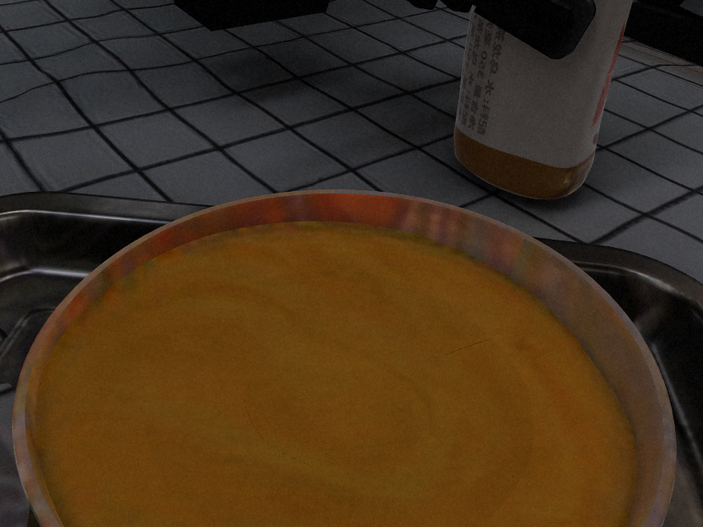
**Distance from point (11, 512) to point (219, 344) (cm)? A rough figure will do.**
7

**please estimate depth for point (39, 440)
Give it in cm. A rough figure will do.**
12

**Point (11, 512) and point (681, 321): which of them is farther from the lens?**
point (681, 321)

